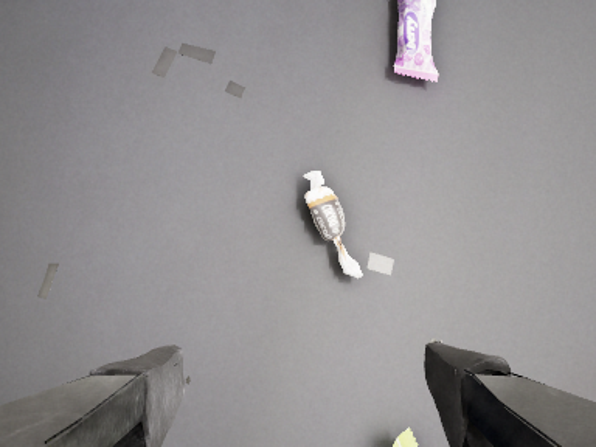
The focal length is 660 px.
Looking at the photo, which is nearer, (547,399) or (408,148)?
(547,399)

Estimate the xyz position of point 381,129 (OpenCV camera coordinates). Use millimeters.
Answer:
(47, -53, 374)

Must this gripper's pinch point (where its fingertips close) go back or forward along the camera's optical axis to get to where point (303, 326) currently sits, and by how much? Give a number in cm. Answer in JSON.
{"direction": "forward", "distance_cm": 16.7}

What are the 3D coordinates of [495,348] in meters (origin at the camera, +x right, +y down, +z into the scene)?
(0.106, 0.067, 0.358)

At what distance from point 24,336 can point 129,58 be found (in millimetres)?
150

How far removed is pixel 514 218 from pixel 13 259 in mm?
269

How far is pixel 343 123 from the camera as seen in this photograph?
36.8 centimetres

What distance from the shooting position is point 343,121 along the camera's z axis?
0.368 m

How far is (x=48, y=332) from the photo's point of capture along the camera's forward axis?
0.298 metres

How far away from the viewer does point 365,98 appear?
37.6 cm

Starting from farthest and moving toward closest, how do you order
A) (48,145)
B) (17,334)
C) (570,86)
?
(570,86), (48,145), (17,334)

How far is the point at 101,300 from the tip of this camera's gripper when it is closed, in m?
0.170

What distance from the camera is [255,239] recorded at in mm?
337

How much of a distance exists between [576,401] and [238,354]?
8.65 inches

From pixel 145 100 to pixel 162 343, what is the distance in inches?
4.93

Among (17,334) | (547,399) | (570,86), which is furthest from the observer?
(570,86)

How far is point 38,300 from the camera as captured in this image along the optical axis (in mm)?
301

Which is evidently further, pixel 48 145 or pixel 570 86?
pixel 570 86

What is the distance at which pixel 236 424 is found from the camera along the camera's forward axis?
0.311m

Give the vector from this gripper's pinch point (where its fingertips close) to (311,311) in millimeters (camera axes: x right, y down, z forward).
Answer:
(7, 13, 170)

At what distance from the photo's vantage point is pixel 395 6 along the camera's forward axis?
1.306 feet

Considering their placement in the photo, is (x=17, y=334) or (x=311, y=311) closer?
(x=17, y=334)

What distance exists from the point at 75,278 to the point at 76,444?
0.214 meters

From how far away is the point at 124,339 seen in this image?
0.307 metres

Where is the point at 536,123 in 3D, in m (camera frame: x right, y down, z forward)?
(0.144, -0.060, 0.404)

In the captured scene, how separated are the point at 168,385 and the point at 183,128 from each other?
21.3 cm

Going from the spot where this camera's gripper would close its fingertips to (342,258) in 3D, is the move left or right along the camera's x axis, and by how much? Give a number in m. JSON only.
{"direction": "right", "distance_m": 0.023}
